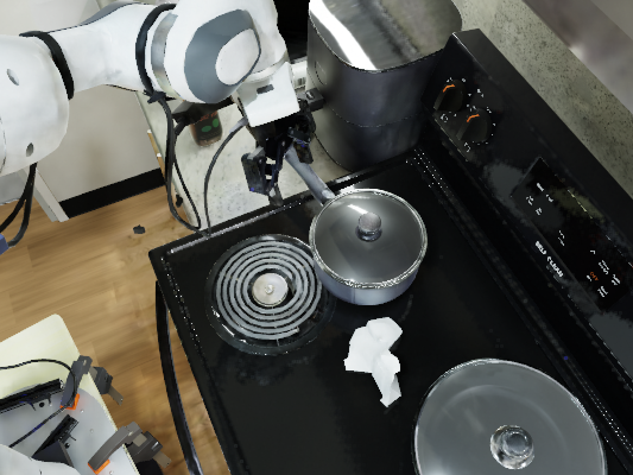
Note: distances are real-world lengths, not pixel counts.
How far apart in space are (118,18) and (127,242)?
5.362 feet

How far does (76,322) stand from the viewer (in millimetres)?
2040

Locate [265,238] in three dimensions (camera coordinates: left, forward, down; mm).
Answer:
(95, 1122, 1)

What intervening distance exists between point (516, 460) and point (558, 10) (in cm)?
69.1

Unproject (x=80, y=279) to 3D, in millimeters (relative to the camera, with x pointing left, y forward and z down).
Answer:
(822, 2124, 147)

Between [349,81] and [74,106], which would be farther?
[74,106]

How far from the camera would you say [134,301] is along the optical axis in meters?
2.079

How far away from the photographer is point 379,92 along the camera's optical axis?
1.062m

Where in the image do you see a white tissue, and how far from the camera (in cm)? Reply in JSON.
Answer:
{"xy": [365, 339], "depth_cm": 101.3}

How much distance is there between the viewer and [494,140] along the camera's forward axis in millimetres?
959

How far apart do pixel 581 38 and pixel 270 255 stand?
0.850 meters

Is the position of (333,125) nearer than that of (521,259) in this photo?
No

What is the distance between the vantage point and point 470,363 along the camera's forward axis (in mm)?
912

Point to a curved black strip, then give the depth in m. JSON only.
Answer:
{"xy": [171, 381], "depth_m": 1.048}

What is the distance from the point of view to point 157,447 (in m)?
1.107

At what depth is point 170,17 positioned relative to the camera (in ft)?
2.069

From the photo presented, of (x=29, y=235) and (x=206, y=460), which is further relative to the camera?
(x=29, y=235)

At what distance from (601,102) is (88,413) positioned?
3.179ft

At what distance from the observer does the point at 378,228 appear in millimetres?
964

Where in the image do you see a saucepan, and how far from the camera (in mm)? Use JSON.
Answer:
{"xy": [331, 283], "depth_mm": 1003}
